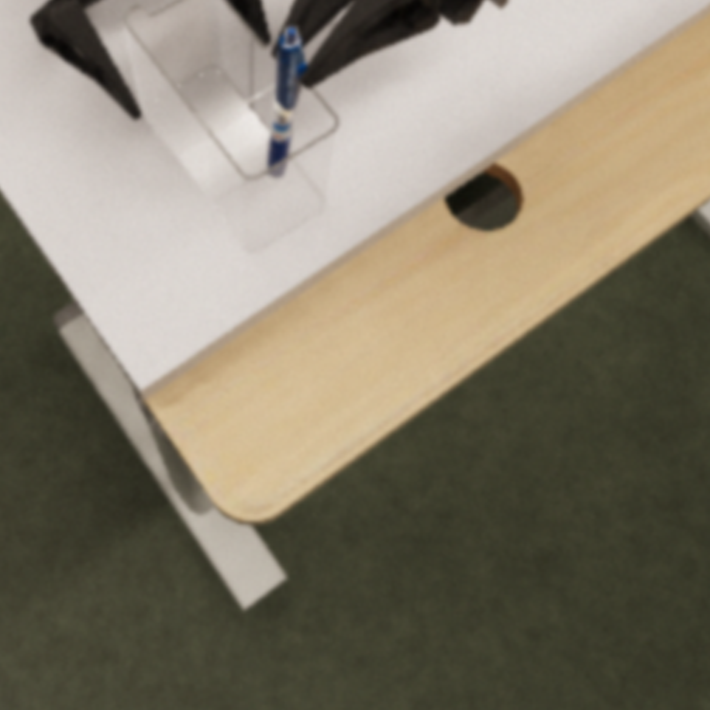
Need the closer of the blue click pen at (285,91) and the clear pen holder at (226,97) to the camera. It's the blue click pen.
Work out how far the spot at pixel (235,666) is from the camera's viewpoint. Around 117.1 centimeters.
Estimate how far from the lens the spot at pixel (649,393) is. 130.8 centimeters, roughly.
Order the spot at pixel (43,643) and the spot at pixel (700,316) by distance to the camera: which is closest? Pretty sure it's the spot at pixel (43,643).
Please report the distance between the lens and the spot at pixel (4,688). Roughly 114.1 centimeters.
